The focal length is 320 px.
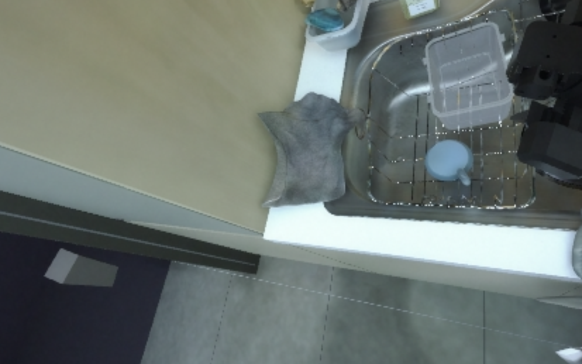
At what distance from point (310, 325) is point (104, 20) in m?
1.367

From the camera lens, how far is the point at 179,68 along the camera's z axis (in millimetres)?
494

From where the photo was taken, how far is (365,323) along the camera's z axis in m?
1.317

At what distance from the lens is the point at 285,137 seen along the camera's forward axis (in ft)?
2.141

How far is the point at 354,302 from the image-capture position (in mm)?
1369

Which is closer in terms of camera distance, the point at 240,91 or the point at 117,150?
the point at 117,150

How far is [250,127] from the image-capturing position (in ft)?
2.057

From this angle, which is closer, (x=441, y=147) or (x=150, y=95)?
(x=150, y=95)

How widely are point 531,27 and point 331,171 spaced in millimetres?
369

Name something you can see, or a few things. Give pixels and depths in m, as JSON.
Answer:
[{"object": "grey cloth", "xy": [314, 147], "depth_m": 0.644}, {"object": "clear plastic container", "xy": [484, 114], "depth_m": 0.544}, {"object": "blue handled disc", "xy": [447, 154], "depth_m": 0.592}]

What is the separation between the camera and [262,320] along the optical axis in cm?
157.9

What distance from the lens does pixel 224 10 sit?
0.569 m

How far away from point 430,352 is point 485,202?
30.99 inches

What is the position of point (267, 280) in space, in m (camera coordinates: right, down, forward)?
(-0.116, 0.487, 1.642)

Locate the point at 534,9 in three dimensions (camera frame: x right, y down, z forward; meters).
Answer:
(0.478, -0.339, 0.603)

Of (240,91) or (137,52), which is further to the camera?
(240,91)

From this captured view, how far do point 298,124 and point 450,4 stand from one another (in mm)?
376

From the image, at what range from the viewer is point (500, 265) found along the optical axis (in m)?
0.426
